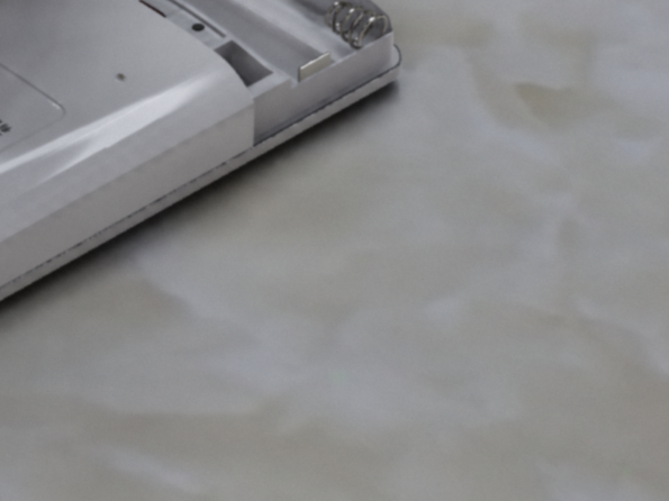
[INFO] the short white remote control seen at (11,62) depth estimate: 0.572 meters
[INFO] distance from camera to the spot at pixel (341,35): 0.596 meters
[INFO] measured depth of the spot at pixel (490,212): 0.579 meters
